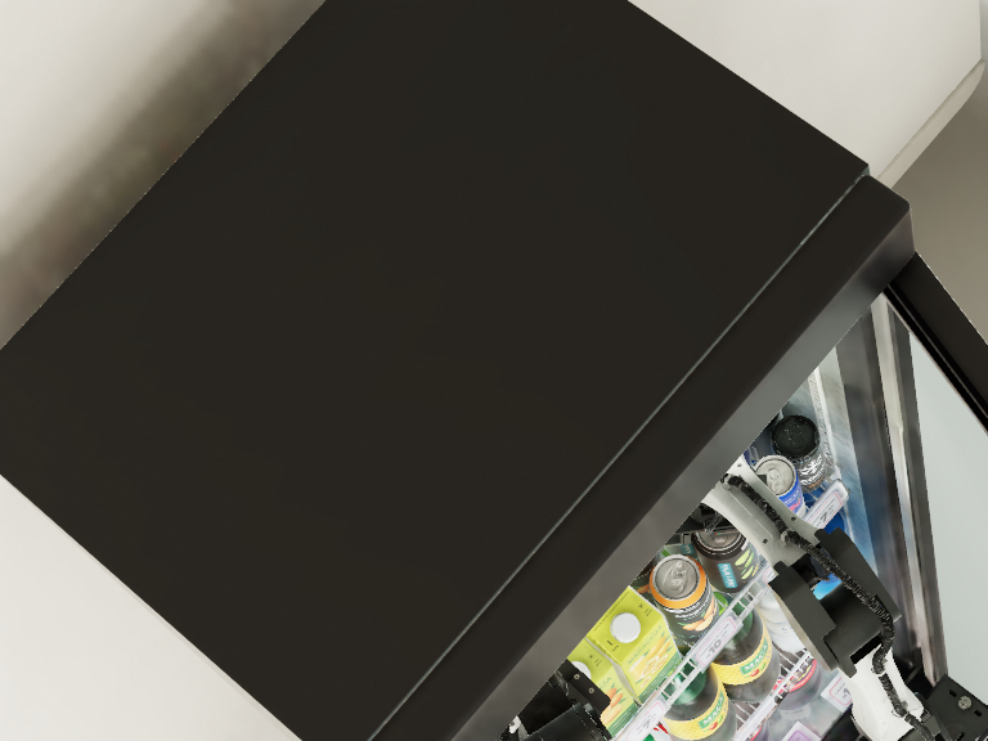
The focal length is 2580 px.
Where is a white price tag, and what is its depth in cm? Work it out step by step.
Pixel: (714, 647)
Opposite edges: (694, 663), (736, 615)
Span in the image = √((736 - 694)² + (663 - 615)²) = 64 px
Real span ≈ 7.5 cm
Depth = focal length · real span / span in the image = 2580 · 7.5 / 64 = 302.3 cm
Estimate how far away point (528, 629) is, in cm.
221.3
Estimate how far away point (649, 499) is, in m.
2.24
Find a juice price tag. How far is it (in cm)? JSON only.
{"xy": [642, 726], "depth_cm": 298.0}
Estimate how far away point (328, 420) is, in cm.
232.2
